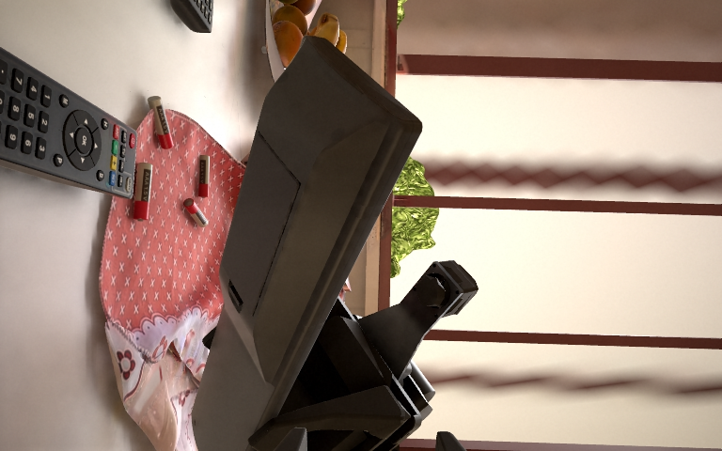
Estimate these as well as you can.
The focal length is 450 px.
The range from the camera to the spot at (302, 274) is 13.7cm.
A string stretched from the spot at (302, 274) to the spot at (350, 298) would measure 118.4cm.
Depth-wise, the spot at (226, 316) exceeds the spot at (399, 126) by 8.4cm.
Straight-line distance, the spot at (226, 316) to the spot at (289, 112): 10.6cm.
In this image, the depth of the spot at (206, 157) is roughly 47.0cm.
